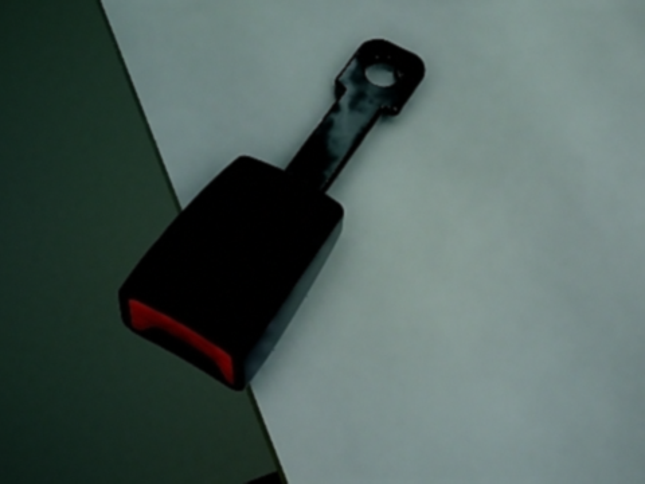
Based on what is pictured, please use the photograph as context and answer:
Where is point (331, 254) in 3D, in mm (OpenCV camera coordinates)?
(3, 5, 398)

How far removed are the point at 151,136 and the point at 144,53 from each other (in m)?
0.035

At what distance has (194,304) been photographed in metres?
0.350

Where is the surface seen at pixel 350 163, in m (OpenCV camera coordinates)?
(0.011, -0.030, 0.416)

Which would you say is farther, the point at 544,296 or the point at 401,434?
the point at 544,296

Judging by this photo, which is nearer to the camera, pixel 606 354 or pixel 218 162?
pixel 606 354

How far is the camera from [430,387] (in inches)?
14.76

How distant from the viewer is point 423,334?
38.4cm

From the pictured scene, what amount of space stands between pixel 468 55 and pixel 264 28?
8.5cm

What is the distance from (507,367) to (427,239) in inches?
2.22

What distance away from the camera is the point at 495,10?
1.481 ft

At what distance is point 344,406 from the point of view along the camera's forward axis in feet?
1.218

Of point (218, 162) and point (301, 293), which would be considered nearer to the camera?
point (301, 293)

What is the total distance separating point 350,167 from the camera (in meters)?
0.415

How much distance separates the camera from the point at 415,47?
1.450 ft

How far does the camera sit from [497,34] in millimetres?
446

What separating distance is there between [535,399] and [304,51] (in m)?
0.169
